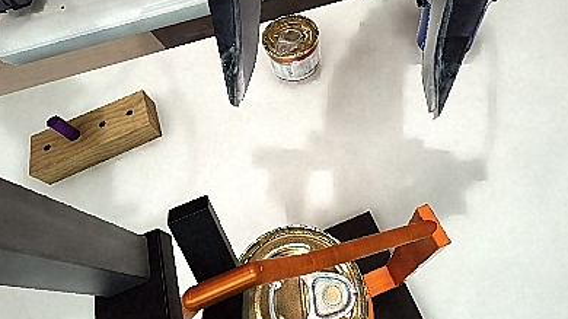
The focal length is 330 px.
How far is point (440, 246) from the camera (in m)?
0.090
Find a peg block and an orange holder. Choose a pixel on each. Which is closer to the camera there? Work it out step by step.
Peg block: at (58, 155), depth ≈ 29.2 cm
Orange holder: at (417, 252), depth ≈ 11.4 cm
Compare the depths: 11.4 < 29.2
Closer to the camera: orange holder
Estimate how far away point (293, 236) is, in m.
0.136
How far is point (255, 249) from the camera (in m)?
0.137
